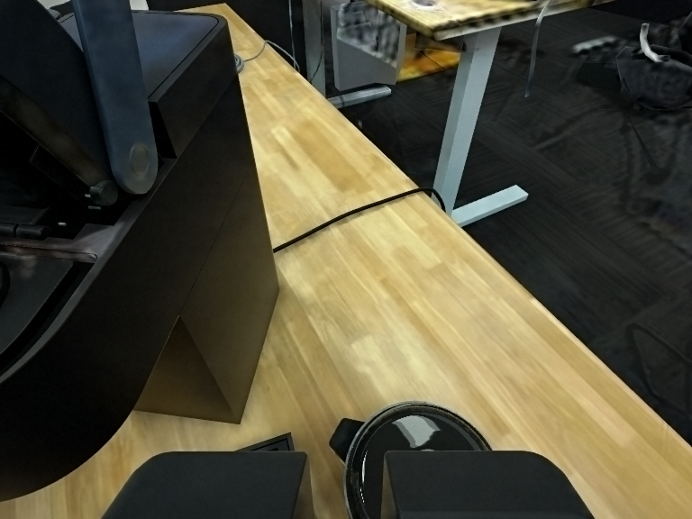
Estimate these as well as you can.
How far does the camera sit from the black cable located at (396, 197)?
618 mm
I'm trying to figure out if point (223, 391) or point (621, 253) is closer to the camera. Which?
point (223, 391)
Point (505, 422) nearer to the lens than point (489, 237)?
yes
Need the farther of point (294, 357) and point (486, 66) from the camera.
point (486, 66)
What's the distance to point (55, 493) from the camera position?
359 mm
